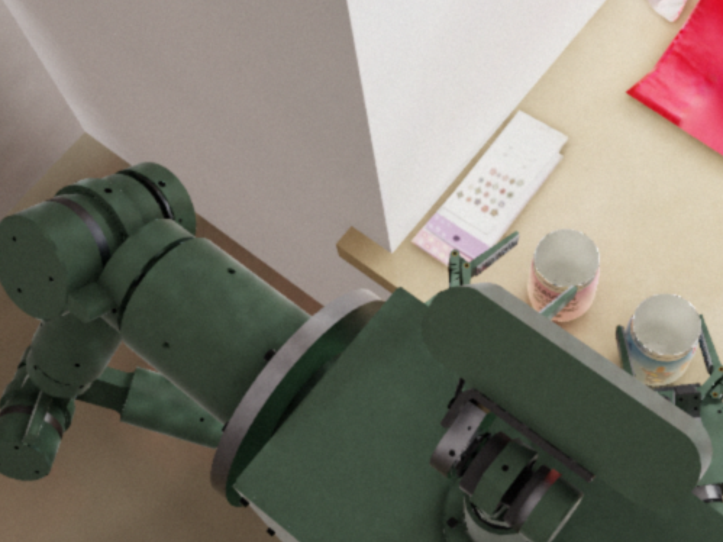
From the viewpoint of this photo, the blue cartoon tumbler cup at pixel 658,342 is 1.46 m away.
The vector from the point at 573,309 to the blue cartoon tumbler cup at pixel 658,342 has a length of 0.12 m.
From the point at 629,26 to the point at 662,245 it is 0.34 m.
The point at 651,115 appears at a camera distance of 1.60 m.
